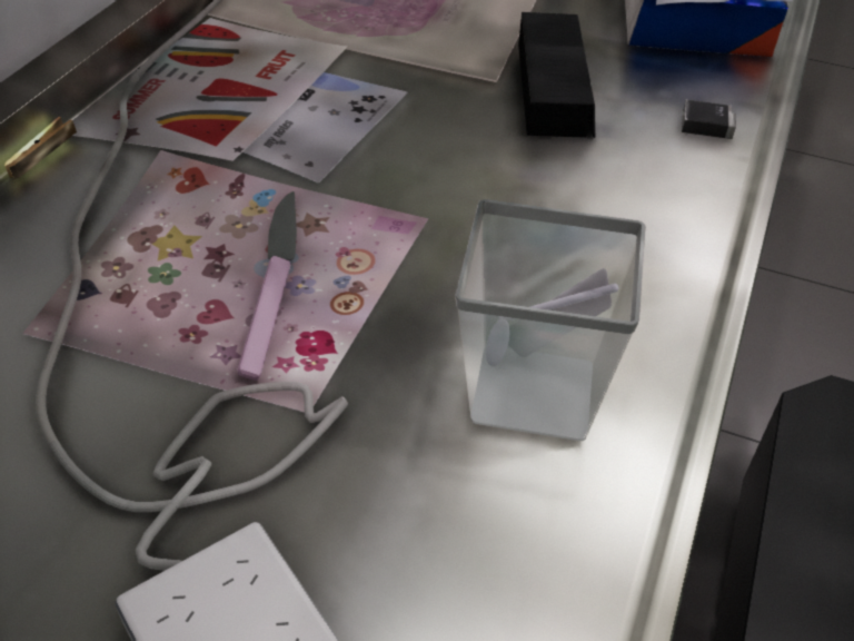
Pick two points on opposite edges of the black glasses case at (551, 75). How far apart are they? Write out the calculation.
Physical span ≈ 6.0 cm
Opposite edges: (521, 78), (588, 72)
Apparent span = sqrt((588 - 521)^2 + (78 - 72)^2) = 67 px
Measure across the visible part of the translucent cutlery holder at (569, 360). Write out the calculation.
Physical span ≈ 13.2 cm
Opposite edges: (529, 432), (561, 209)
Apparent span = sqrt((561 - 529)^2 + (432 - 209)^2) = 225 px
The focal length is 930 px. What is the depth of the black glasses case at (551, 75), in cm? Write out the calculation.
Depth = focal length * physical span / apparent span = 930 * 6.0 / 67 = 83.3 cm
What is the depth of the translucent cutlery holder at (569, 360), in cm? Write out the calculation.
Depth = focal length * physical span / apparent span = 930 * 13.2 / 225 = 54.6 cm
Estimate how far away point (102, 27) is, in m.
0.820
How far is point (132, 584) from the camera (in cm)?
48.5
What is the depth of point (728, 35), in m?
0.874
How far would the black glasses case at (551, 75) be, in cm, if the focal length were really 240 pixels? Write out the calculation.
Depth = focal length * physical span / apparent span = 240 * 6.0 / 67 = 21.5 cm
